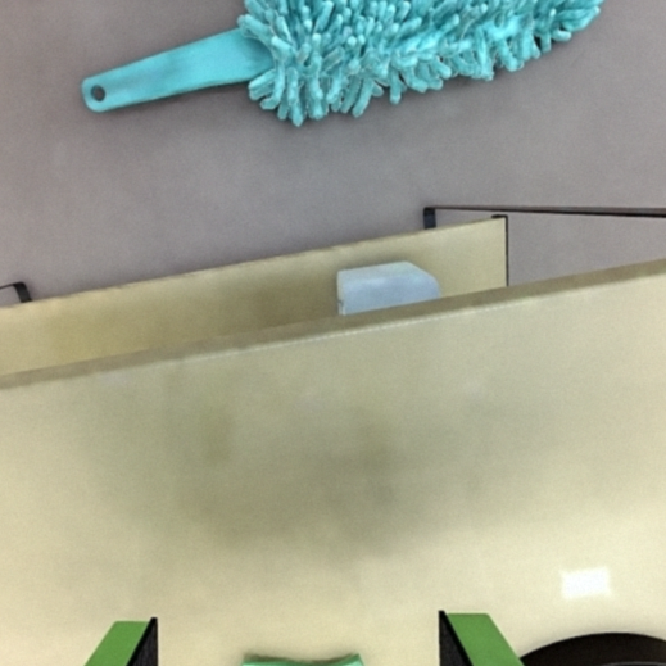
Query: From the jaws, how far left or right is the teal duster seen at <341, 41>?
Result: 3.3cm right
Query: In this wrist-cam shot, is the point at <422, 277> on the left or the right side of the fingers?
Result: right
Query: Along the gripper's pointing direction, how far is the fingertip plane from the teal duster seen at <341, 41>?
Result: 25.0cm
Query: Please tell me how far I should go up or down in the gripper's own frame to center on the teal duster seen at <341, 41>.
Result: 28.3cm up
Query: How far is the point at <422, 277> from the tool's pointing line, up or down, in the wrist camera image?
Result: 9.3cm up
